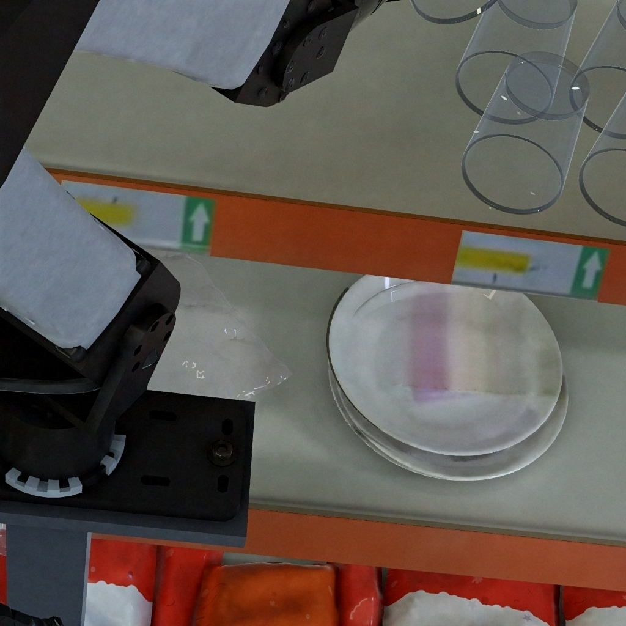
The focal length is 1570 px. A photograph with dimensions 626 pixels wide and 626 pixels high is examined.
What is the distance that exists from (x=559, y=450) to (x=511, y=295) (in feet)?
0.47

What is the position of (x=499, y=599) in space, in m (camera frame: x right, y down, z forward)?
(0.200, 0.307, 1.683)

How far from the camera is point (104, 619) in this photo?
1.65 m

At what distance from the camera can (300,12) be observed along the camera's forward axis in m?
0.68

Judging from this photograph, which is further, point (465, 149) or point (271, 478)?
point (271, 478)

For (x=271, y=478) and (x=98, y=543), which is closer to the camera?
(x=271, y=478)

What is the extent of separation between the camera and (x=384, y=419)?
129.5 centimetres

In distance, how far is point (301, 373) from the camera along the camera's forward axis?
4.442 ft

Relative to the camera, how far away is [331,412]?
133.5 cm

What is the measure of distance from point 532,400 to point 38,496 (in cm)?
62.3

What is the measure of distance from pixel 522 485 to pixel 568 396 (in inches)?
4.20

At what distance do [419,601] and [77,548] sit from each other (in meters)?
0.86

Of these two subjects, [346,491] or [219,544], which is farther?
[346,491]

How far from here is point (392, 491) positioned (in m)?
1.30

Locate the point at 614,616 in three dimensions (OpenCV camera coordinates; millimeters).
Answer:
(326, 328, 1694)

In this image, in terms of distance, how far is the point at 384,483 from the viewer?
130.2 cm

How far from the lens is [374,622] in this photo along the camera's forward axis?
5.535ft

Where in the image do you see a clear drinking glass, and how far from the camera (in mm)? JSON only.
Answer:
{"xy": [519, 165], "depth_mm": 957}
